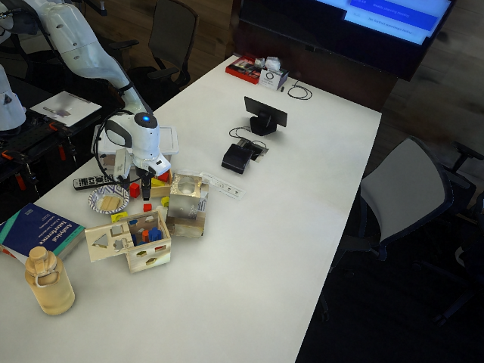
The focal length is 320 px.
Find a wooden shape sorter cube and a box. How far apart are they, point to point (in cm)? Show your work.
Wooden shape sorter cube: pixel (151, 252), depth ≈ 107.2 cm
Box: pixel (184, 207), depth ≈ 121.2 cm
Difference across the image ≈ 16.3 cm
Depth difference = 121.2 - 107.2 = 14.0 cm
Distance = √(difference across the image² + depth difference²) = √(16.3² + 14.0²) = 21.5 cm
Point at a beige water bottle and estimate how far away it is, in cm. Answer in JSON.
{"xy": [56, 299], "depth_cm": 91.5}
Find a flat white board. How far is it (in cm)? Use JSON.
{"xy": [63, 102], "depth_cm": 146.7}
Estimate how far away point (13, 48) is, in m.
1.981
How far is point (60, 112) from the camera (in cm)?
141.3
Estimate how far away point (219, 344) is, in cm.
99.9
